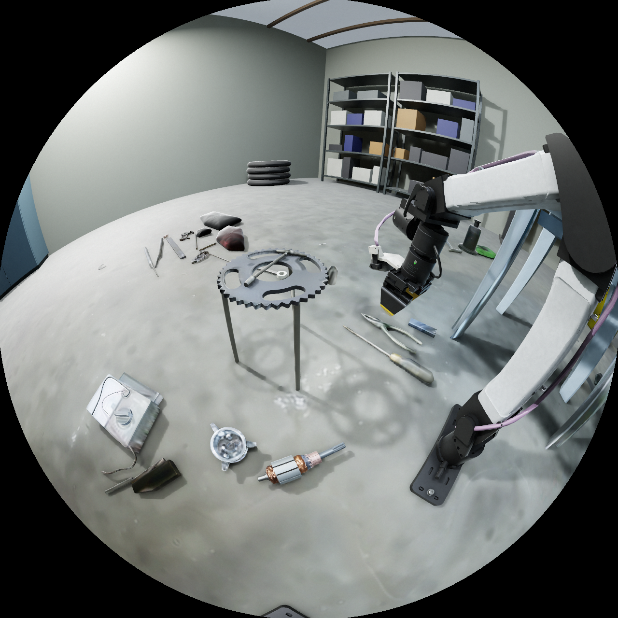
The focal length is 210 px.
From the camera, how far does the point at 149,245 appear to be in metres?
0.894

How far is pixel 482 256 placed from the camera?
104.8 centimetres

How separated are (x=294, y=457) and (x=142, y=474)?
262mm

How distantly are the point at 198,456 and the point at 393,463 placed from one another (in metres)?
0.314

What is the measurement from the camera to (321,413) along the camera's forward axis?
1.107 ft

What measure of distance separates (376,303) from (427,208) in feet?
1.130

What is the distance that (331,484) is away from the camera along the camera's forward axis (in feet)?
0.796

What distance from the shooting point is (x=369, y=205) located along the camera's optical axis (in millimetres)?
1646

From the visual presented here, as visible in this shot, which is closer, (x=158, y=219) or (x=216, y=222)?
(x=216, y=222)

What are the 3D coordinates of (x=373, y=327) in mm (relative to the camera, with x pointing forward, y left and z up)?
(508, -159, -45)

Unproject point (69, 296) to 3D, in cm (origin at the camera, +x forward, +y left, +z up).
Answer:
(53.2, 109.4, 5.6)

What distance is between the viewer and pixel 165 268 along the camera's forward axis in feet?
2.275

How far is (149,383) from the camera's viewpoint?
34.1cm

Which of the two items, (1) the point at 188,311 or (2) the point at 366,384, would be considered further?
(1) the point at 188,311

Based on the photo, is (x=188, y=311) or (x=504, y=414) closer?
(x=504, y=414)

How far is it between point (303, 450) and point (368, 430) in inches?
4.44

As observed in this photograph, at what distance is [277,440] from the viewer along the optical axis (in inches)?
11.63
